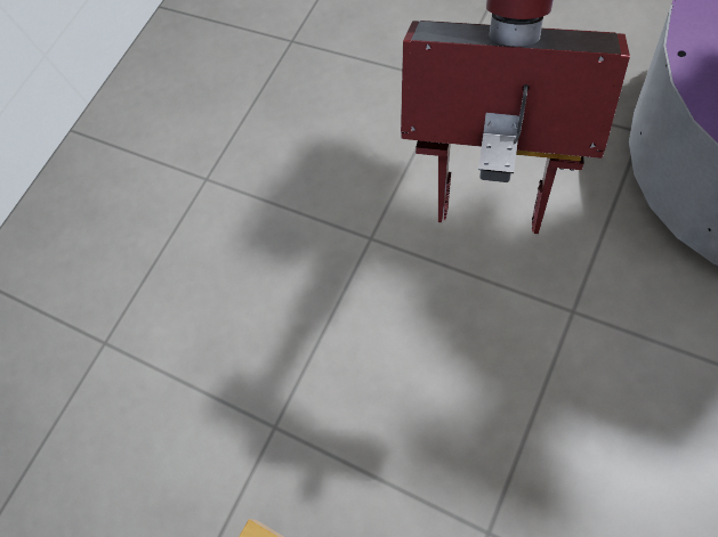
Input: What's farther from the viewpoint: the spot at pixel column 387, row 331 or the spot at pixel column 281, row 87?
Output: The farther one is the spot at pixel column 281, row 87.
Input: what is distance of the spot at pixel column 495, row 18 to the camera
Output: Estimated at 0.46 m.
Input: Tell me the distance from the viewpoint to the spot at pixel column 53, row 113.
Output: That's 1.44 m.
Input: I need to know: is the spot at pixel column 490, row 137 nearer the camera than the spot at pixel column 58, row 131 is? (Y/N)
Output: Y.
Input: Tell me how far into the scene the spot at pixel column 159, row 3 sits, measured from the camera.
Output: It's about 1.61 m away.
Input: Not the pixel distance, the real one: how far is the spot at pixel column 490, row 137 from the spot at pixel column 281, row 87?
Output: Somewhere around 1.02 m.
